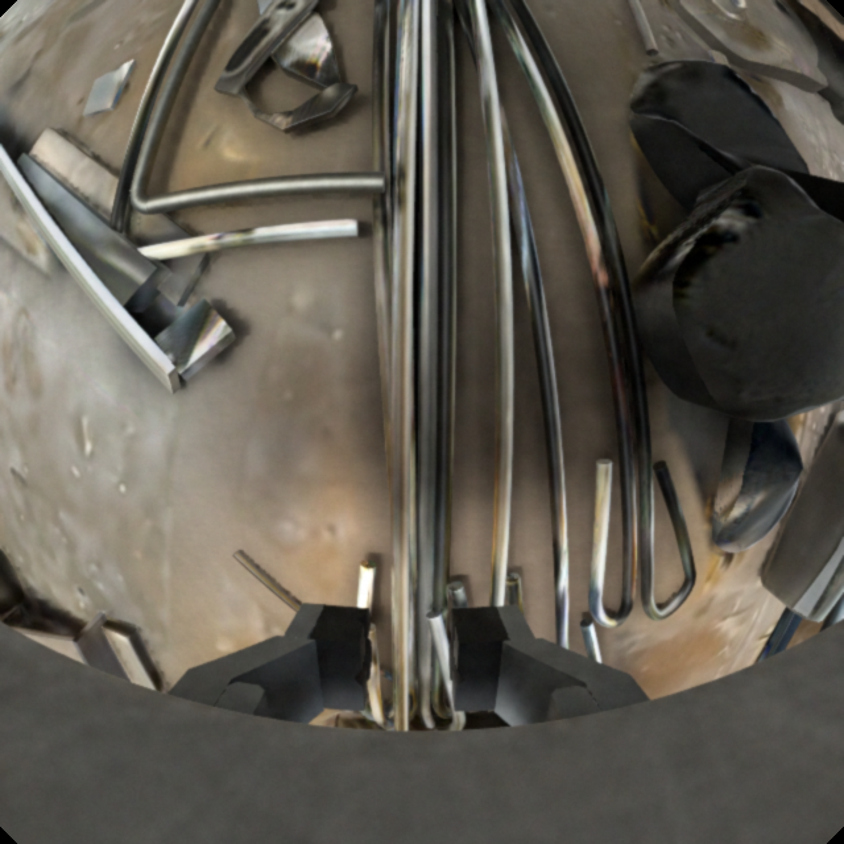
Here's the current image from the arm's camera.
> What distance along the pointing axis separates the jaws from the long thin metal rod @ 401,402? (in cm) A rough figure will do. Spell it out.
Three centimetres.
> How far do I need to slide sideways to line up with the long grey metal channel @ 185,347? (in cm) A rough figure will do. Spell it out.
Left by seven centimetres.
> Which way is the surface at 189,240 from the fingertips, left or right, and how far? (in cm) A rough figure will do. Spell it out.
Left by seven centimetres.
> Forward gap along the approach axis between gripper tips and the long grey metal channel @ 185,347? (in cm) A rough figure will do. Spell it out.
Three centimetres.
